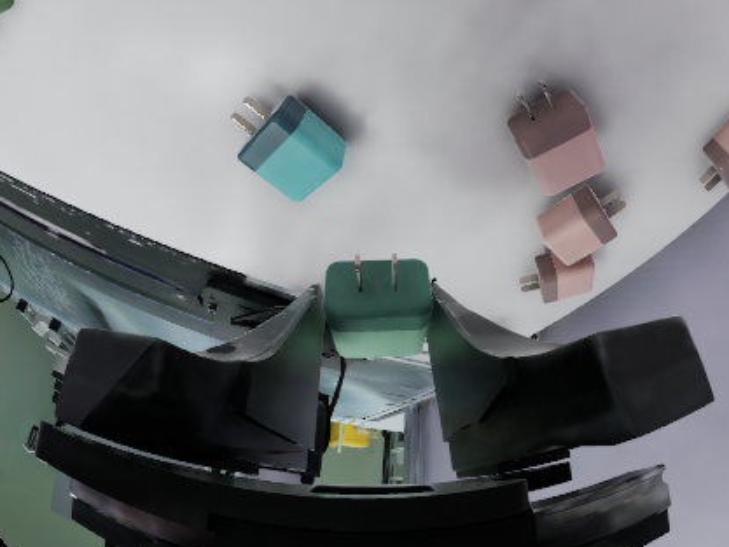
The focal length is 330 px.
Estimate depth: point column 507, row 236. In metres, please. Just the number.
0.224
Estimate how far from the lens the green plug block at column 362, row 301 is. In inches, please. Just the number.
4.8
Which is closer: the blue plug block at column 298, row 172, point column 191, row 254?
blue plug block at column 298, row 172
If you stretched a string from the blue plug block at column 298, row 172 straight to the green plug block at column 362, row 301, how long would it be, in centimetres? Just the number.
8.3
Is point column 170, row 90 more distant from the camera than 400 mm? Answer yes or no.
no
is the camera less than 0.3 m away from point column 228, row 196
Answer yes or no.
yes
